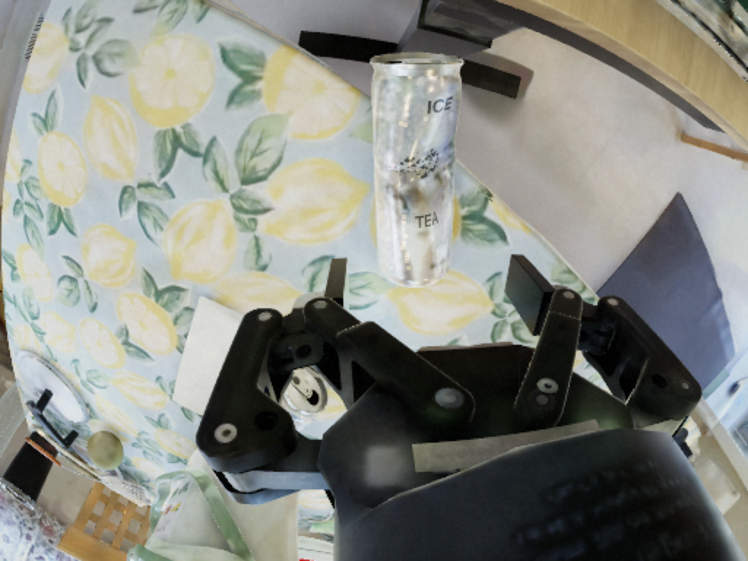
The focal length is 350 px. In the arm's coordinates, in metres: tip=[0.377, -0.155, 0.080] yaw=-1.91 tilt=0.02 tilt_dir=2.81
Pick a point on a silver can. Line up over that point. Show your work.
Silver can: at (415, 254)
Spot straight below the gripper: (415, 229)
Error right in the image ≈ 0.001 m
Error up in the image ≈ -0.018 m
Image right, in the arm's axes = (cos(yaw), sin(yaw)) = (cos(-1.91), sin(-1.91)) = (-0.333, -0.943)
Image up, in the arm's axes = (-sin(yaw), cos(yaw)) = (0.943, -0.333)
Move = error right × image right + error up × image up = 0.001 × (-0.333, -0.943) + (-0.018) × (0.943, -0.333) = (-0.017, 0.005) m
New position = tip + move = (0.377, -0.155) + (-0.017, 0.005) = (0.360, -0.150) m
Distance to move = √((-0.017)² + 0.005²) = 0.018 m
Lined up already (within 0.02 m)? 0.018 < 0.02, so yes
